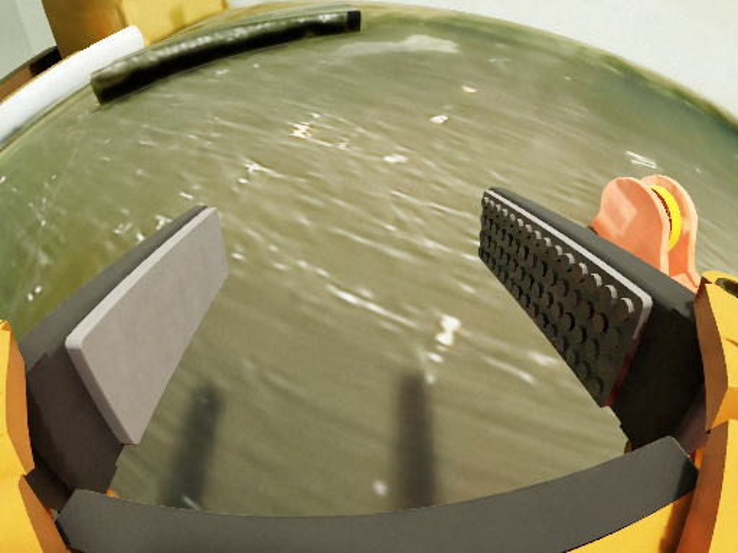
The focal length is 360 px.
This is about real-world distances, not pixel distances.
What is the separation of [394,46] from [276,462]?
1.518ft

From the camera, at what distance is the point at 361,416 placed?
13.4 cm

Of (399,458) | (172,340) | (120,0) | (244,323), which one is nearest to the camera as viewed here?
(172,340)

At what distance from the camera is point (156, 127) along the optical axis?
294 mm

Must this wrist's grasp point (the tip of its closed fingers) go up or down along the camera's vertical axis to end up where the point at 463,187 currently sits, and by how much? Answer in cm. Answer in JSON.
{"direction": "up", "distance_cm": 3.8}

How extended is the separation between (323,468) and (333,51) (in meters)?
0.447

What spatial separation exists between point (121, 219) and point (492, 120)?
297mm

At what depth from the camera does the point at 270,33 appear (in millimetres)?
403

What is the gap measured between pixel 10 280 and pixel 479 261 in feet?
1.090

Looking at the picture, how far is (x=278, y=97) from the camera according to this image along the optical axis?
0.308 metres

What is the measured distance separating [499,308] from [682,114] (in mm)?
481

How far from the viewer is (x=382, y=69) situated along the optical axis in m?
0.343

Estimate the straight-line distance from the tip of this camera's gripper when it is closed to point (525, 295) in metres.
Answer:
0.056

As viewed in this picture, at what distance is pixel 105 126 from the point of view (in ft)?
1.042

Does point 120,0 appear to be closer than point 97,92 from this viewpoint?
No

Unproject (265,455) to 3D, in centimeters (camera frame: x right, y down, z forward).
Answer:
(-4.0, 6.9, 12.4)

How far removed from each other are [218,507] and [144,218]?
18.7 cm

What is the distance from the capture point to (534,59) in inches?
15.39

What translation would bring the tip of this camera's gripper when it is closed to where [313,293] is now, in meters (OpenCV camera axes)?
(-0.021, 0.025, 0.063)

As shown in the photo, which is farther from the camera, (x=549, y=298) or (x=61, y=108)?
(x=61, y=108)

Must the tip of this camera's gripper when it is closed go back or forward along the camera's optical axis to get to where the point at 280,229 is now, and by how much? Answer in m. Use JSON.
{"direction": "forward", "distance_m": 0.090}

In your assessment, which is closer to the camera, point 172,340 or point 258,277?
point 172,340

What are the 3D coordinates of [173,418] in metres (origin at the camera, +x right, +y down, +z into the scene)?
(-0.084, 0.061, 0.132)

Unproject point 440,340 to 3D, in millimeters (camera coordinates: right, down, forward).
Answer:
(31, 28, 153)

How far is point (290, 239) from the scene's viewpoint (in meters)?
0.192

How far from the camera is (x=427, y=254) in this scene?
18.3 cm

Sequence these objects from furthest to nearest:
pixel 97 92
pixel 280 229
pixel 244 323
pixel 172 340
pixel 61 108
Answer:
pixel 61 108, pixel 97 92, pixel 280 229, pixel 244 323, pixel 172 340
